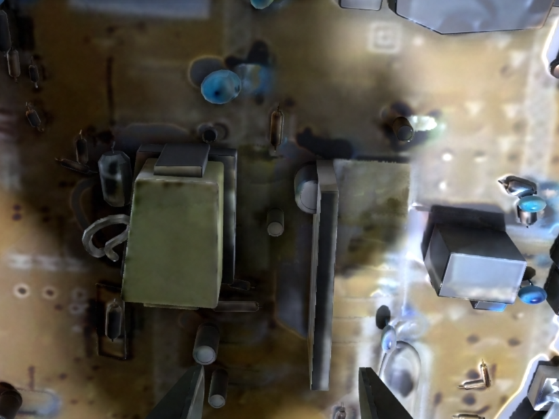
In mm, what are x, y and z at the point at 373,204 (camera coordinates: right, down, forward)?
(24, -1, 207)

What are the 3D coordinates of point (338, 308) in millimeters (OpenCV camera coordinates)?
(16, 27, 217)

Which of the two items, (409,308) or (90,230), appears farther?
(409,308)

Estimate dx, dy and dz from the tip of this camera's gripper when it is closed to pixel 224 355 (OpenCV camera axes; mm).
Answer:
(-16, 3, 43)

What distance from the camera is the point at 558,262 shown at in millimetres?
205

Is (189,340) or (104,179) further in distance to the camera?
(189,340)

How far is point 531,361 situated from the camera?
222 millimetres

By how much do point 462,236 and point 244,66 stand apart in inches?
2.71

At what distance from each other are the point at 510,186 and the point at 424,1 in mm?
54

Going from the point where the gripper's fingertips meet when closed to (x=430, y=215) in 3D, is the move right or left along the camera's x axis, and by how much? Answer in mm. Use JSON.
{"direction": "right", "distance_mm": 39}

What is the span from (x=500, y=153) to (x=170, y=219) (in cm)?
8.4

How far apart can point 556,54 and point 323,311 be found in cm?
8.4

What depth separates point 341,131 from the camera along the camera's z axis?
200 mm

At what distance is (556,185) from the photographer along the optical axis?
20.5 centimetres

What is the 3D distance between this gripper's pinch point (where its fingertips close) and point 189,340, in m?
0.049

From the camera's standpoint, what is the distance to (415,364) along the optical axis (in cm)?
21.9

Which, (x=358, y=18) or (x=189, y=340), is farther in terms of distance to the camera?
(x=189, y=340)

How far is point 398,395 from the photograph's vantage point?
8.71 inches

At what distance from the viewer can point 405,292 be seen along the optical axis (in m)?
0.215

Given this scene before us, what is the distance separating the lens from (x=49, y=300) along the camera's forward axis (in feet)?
0.710

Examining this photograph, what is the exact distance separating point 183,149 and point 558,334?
114 millimetres

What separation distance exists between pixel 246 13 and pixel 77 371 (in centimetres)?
10.9

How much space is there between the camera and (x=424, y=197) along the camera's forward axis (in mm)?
206

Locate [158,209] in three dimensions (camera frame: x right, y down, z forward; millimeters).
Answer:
(-27, 0, 182)
